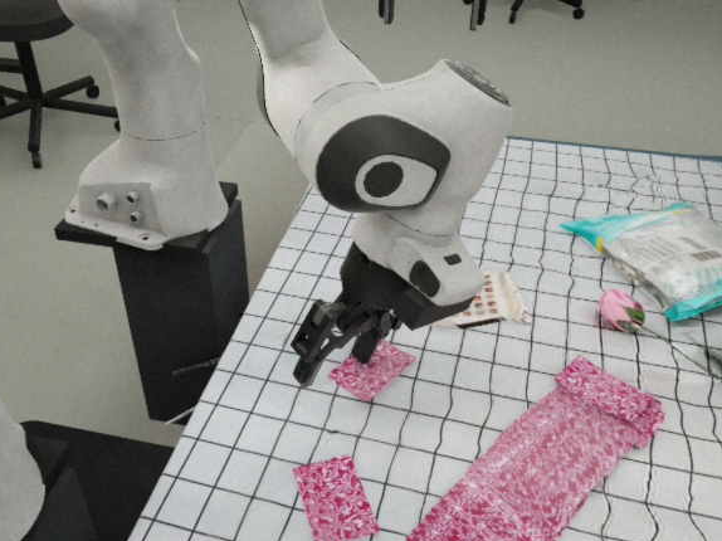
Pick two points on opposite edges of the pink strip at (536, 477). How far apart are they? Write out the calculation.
Real size: about 9.9 cm
Endpoints: (495, 438), (574, 513)
Size in pixels = sqrt((574 - 495)^2 + (513 - 438)^2) = 109 px
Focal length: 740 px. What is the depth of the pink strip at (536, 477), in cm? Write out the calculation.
Distance from the camera = focal length * real size / size in pixels = 740 * 9.9 / 109 = 67.2 cm
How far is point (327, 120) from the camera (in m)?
0.560
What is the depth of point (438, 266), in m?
0.638
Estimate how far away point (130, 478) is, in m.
1.370
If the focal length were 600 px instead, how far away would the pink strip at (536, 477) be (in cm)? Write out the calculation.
Distance from the camera = focal length * real size / size in pixels = 600 * 9.9 / 109 = 54.5 cm
